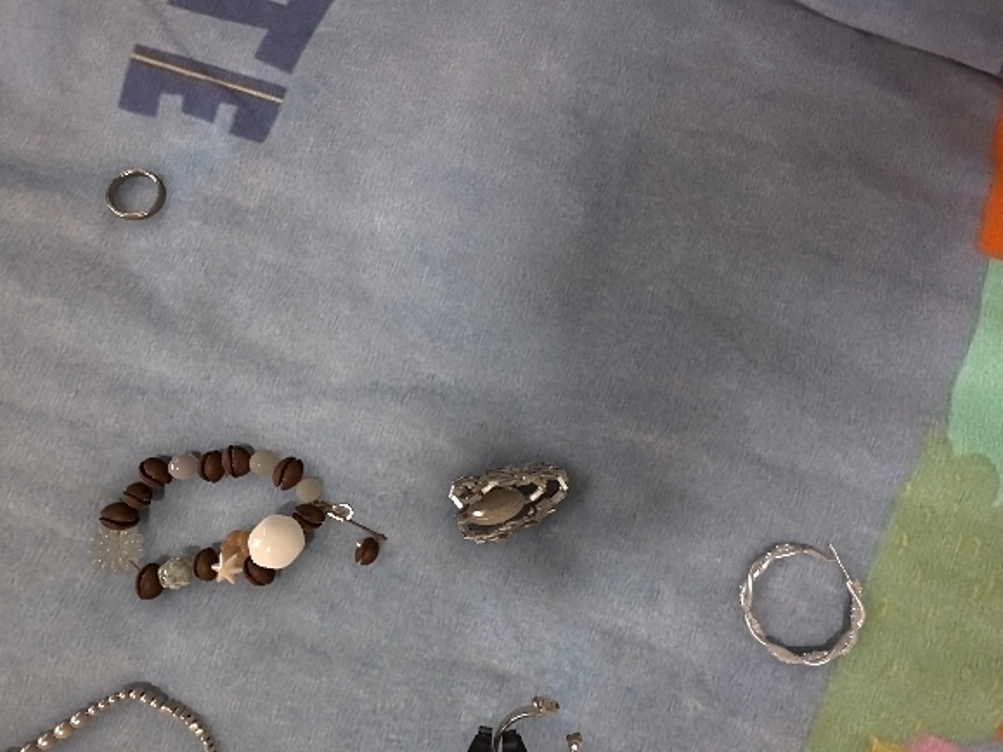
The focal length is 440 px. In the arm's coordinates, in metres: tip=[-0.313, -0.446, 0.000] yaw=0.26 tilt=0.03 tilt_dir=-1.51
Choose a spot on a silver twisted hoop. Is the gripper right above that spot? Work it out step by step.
Silver twisted hoop: pixel (842, 647)
Where the gripper would land: (502, 628)
Error right in the image ≈ 0.116 m
Error up in the image ≈ -0.003 m
Image right, in the arm's axes = (cos(yaw), sin(yaw)) = (cos(0.26), sin(0.26)) = (0.966, 0.257)
Image up, in the arm's axes = (-sin(yaw), cos(yaw)) = (-0.257, 0.966)
Move = error right * image right + error up * image up = 0.116 * (0.966, 0.257) + (-0.003) * (-0.257, 0.966) = (0.113, 0.027) m
Target = tip + move = (-0.313, -0.446) + (0.113, 0.027) = (-0.200, -0.419) m
Length of the move = sqrt(0.113^2 + 0.027^2) = 0.116 m
Lined up (within 0.02 m)? 0.116 >= 0.02, so no
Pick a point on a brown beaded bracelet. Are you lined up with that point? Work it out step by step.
Brown beaded bracelet: pixel (115, 529)
Where the gripper would land: (502, 628)
Error right in the image ≈ -0.135 m
Error up in the image ≈ 0.038 m
Image right, in the arm's axes = (cos(yaw), sin(yaw)) = (cos(0.26), sin(0.26)) = (0.966, 0.257)
Image up, in the arm's axes = (-sin(yaw), cos(yaw)) = (-0.257, 0.966)
Move = error right * image right + error up * image up = -0.135 * (0.966, 0.257) + 0.038 * (-0.257, 0.966) = (-0.140, 0.002) m
Target = tip + move = (-0.313, -0.446) + (-0.140, 0.002) = (-0.453, -0.444) m
Length of the move = sqrt((-0.140)^2 + 0.002^2) = 0.140 m
Lined up (within 0.02 m)? 0.140 >= 0.02, so no
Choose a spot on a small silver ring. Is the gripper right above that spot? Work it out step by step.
Small silver ring: pixel (139, 217)
Where the gripper would land: (502, 628)
Error right in the image ≈ -0.131 m
Error up in the image ≈ 0.149 m
Image right, in the arm's axes = (cos(yaw), sin(yaw)) = (cos(0.26), sin(0.26)) = (0.966, 0.257)
Image up, in the arm's axes = (-sin(yaw), cos(yaw)) = (-0.257, 0.966)
Move = error right * image right + error up * image up = -0.131 * (0.966, 0.257) + 0.149 * (-0.257, 0.966) = (-0.165, 0.110) m
Target = tip + move = (-0.313, -0.446) + (-0.165, 0.110) = (-0.478, -0.336) m
Length of the move = sqrt((-0.165)^2 + 0.110^2) = 0.198 m
Lined up (within 0.02 m)? 0.198 >= 0.02, so no
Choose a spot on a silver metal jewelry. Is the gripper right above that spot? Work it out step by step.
Silver metal jewelry: pixel (503, 508)
Where the gripper would land: (502, 628)
Error right in the image ≈ 0.001 m
Error up in the image ≈ 0.044 m
Image right, in the arm's axes = (cos(yaw), sin(yaw)) = (cos(0.26), sin(0.26)) = (0.966, 0.257)
Image up, in the arm's axes = (-sin(yaw), cos(yaw)) = (-0.257, 0.966)
Move = error right * image right + error up * image up = 0.001 * (0.966, 0.257) + 0.044 * (-0.257, 0.966) = (-0.010, 0.043) m
Target = tip + move = (-0.313, -0.446) + (-0.010, 0.043) = (-0.323, -0.403) m
Length of the move = sqrt((-0.010)^2 + 0.043^2) = 0.044 m
Lined up (within 0.02 m)? 0.044 >= 0.02, so no
